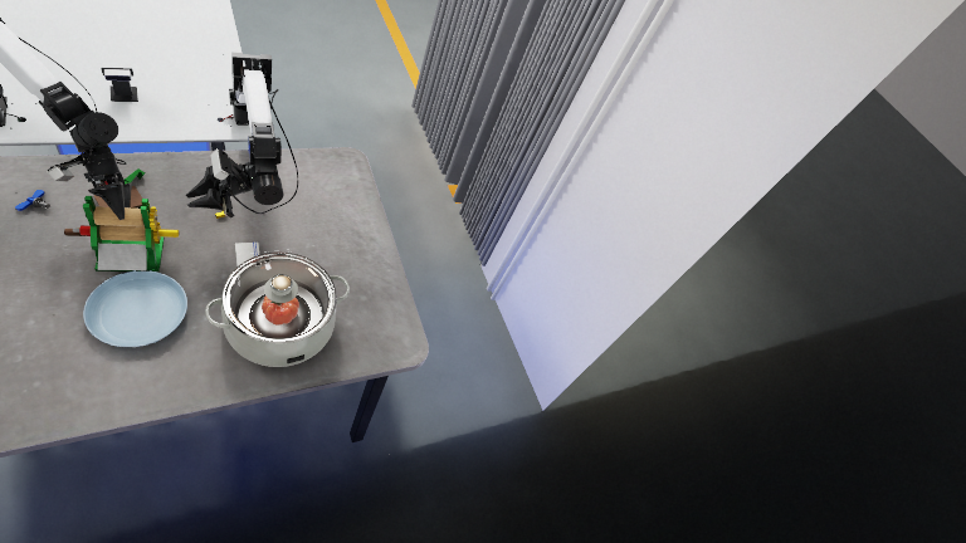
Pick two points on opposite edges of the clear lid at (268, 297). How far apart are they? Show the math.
Physical span ≈ 23.6 cm
Endpoints: (221, 297), (335, 297)
Span in pixels = 335 − 221 = 114 px
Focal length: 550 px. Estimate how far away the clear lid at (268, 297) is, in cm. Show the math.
Depth = focal length × physical span / span in pixels = 550 × 23.6 / 114 = 113.9 cm
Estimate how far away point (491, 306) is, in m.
2.500
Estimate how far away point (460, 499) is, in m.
1.964
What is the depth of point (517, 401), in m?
2.260
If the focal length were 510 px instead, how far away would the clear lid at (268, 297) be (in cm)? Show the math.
Depth = focal length × physical span / span in pixels = 510 × 23.6 / 114 = 105.6 cm
